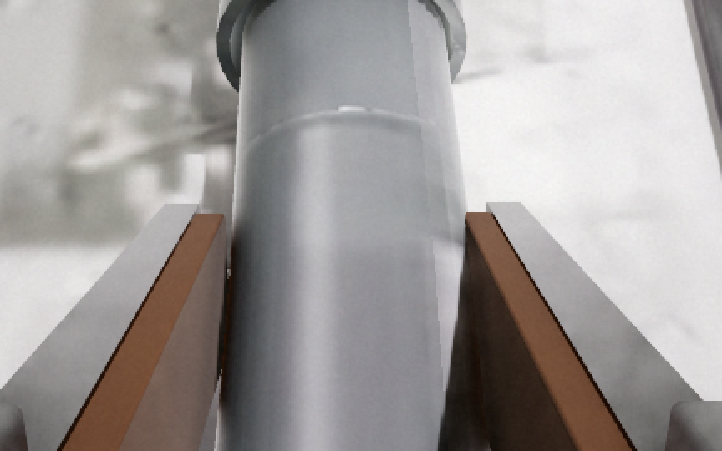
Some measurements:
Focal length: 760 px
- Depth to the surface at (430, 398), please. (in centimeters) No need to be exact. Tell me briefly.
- Around 6 centimetres.
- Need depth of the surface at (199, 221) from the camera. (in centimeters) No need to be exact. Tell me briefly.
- 8 centimetres from the camera.
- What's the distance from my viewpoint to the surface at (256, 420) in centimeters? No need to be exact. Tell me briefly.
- 6 centimetres from the camera.
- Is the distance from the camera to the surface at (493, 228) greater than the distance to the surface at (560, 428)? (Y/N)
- Y
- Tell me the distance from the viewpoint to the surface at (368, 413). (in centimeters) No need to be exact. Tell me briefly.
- 6 centimetres from the camera.
